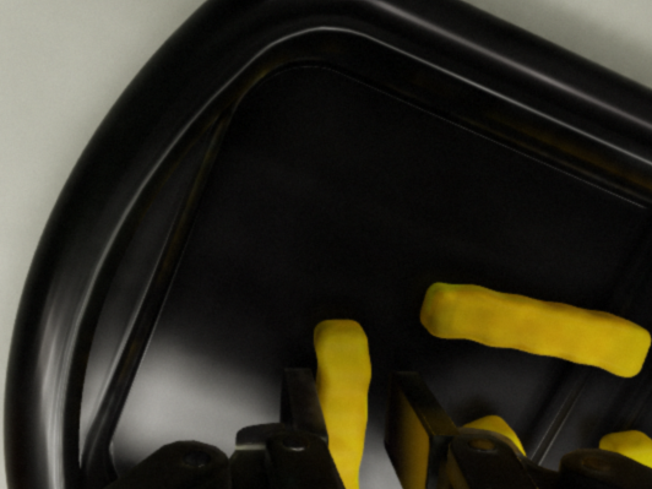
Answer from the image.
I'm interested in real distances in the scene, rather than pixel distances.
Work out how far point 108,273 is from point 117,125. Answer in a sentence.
A string stretched from point 108,273 to point 117,125 would measure 1.1 in.
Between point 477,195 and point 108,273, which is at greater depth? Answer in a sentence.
Of point 477,195 and point 108,273, the more distant from the viewpoint is point 477,195.
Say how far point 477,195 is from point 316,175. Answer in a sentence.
A straight line from point 477,195 to point 316,175 would be 1.5 in long.
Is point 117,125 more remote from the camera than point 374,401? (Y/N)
N.
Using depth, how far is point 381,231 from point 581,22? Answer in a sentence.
The actual distance between point 381,231 and point 581,22 is close to 2.5 in.
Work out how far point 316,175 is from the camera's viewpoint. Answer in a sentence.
From the viewpoint of this photo, point 316,175 is 6.1 in away.
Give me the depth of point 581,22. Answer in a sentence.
The camera is separated from point 581,22 by 6.2 in.
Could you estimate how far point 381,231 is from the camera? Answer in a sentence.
From the look of it, point 381,231 is 6.3 in from the camera.
